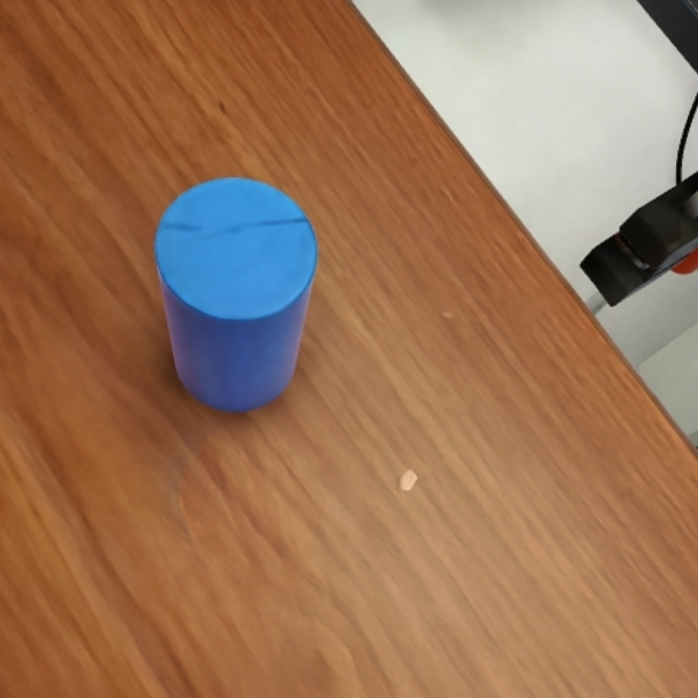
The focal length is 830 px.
What's the minimum gripper opening that fits around the blue cylinder block at pixel [207, 266]?
=> approximately 30mm
Tell me the distance from the viewpoint to the blue cylinder block at pixel [207, 266].
=> approximately 153mm
